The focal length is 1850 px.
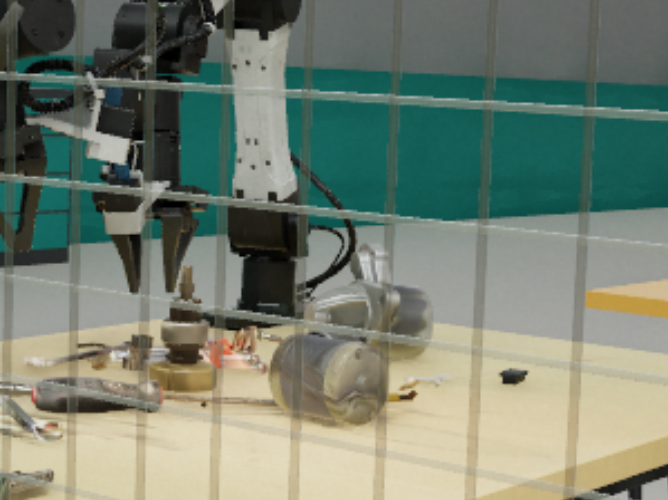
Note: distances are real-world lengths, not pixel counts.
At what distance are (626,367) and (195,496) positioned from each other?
790 millimetres

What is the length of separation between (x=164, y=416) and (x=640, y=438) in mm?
399

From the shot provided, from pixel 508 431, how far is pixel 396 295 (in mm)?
324

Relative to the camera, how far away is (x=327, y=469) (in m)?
1.37

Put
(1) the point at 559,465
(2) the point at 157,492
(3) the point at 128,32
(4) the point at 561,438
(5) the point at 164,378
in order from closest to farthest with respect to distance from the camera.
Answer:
1. (2) the point at 157,492
2. (1) the point at 559,465
3. (4) the point at 561,438
4. (5) the point at 164,378
5. (3) the point at 128,32

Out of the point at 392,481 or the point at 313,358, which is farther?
the point at 313,358

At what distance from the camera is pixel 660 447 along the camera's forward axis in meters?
1.56

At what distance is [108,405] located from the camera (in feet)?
5.03

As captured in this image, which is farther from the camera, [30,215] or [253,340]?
[253,340]

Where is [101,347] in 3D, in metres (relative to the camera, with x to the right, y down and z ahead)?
(-0.237, 0.099, 1.886)

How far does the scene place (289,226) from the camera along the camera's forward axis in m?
2.09

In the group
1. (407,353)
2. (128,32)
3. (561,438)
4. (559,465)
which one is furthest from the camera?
(407,353)

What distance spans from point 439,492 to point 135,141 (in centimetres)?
59.8

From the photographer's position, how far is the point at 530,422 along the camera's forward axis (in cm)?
159.7

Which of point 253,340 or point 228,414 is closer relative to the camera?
point 228,414

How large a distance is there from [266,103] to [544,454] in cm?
70.2

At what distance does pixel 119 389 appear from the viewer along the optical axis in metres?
1.54

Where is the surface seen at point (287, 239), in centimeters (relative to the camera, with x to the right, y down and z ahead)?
(-5.3, -1.1, 209.6)

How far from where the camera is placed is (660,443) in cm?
155.9

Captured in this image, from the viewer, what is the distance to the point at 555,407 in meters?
1.68

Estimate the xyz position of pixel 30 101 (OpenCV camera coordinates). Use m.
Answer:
(-0.243, -0.119, 1.485)

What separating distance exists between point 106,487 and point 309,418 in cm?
32.2

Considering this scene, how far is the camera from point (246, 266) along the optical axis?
6.971 feet
